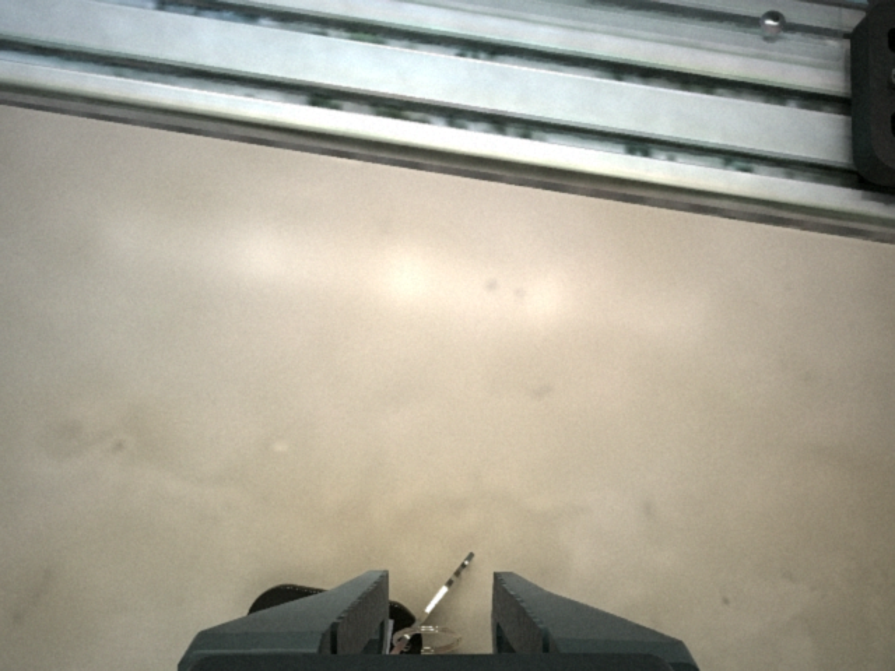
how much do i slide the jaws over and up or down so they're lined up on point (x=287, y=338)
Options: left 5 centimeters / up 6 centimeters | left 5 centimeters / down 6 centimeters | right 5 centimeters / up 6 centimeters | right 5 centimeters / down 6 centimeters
left 5 centimeters / up 6 centimeters
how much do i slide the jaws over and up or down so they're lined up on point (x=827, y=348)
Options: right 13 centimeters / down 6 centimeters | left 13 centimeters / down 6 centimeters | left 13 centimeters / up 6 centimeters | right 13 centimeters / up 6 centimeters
right 13 centimeters / up 6 centimeters
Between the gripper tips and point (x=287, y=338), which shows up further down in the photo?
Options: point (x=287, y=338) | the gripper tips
the gripper tips
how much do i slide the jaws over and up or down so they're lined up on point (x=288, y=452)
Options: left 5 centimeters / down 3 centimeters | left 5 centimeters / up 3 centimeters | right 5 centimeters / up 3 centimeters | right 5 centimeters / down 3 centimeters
left 5 centimeters / up 3 centimeters
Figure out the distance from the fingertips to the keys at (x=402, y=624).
2 centimeters
